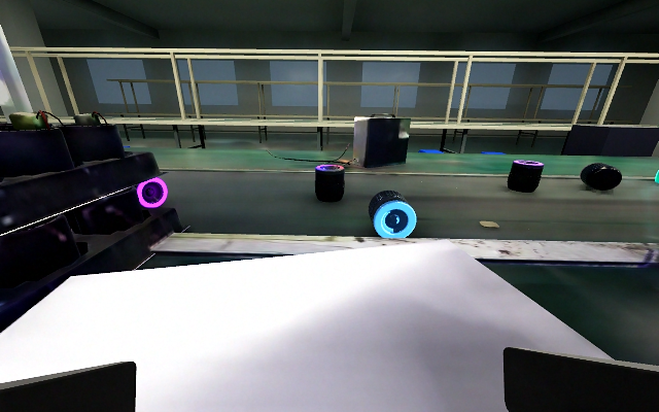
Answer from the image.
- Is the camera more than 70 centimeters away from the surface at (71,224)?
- No.
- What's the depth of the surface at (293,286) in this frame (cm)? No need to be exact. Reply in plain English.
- The camera is separated from the surface at (293,286) by 19 centimeters.
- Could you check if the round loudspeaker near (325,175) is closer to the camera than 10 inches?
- No.
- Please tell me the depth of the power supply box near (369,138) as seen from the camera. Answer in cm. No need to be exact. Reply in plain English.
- The estimated depth of the power supply box near (369,138) from the camera is 74 centimeters.
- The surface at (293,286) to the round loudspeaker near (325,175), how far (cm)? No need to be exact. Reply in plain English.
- As the crow flies, the surface at (293,286) to the round loudspeaker near (325,175) is 31 centimeters.
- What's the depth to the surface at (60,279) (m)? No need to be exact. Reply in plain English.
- From the viewpoint of this photo, the surface at (60,279) is 0.21 meters away.
